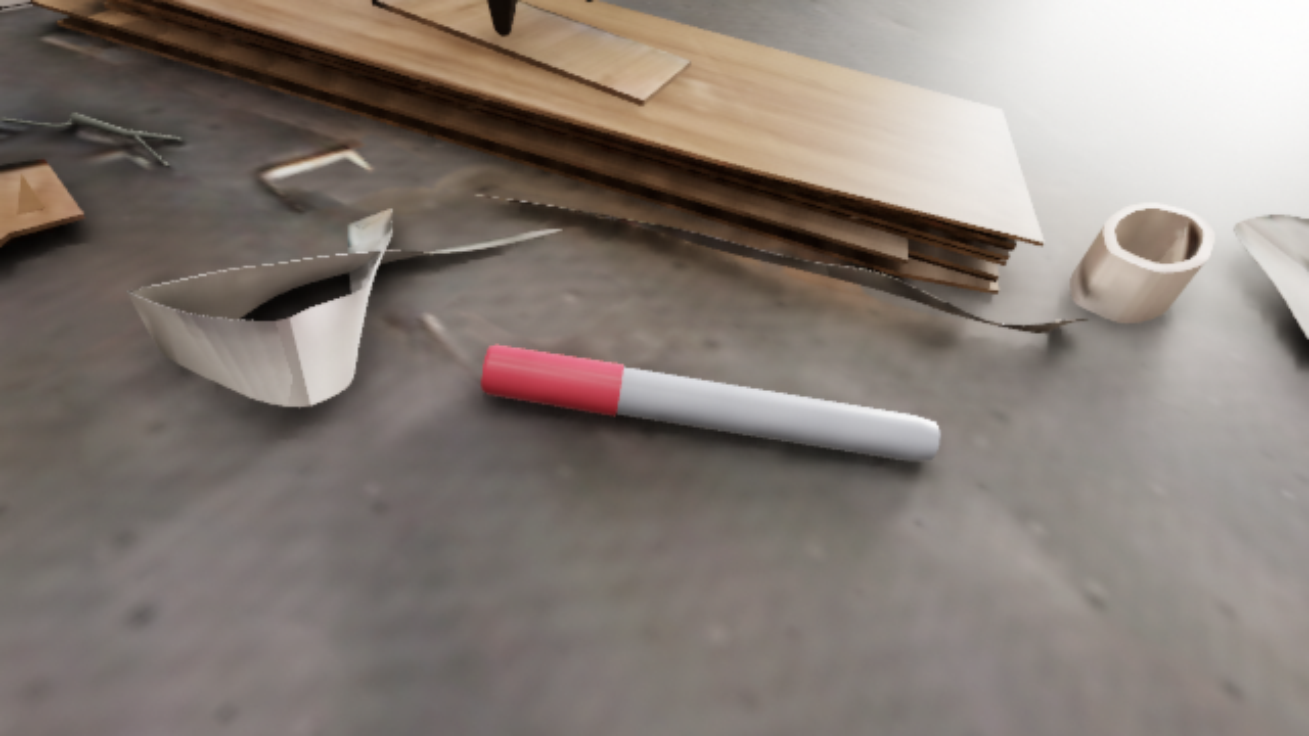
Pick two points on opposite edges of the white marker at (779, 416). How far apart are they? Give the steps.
True size: about 10.3 cm
Edge pixels: (620, 390), (938, 442)
Size in pixels = sqrt((938 - 620)^2 + (442 - 390)^2) = 322 px
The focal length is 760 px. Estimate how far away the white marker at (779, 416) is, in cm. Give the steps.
Distance = focal length * true size / size in pixels = 760 * 10.3 / 322 = 24.3 cm
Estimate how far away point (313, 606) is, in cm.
18.5
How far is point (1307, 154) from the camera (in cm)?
55.3
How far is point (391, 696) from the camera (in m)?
0.17
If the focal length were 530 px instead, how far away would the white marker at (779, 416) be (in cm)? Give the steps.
Distance = focal length * true size / size in pixels = 530 * 10.3 / 322 = 17.0 cm
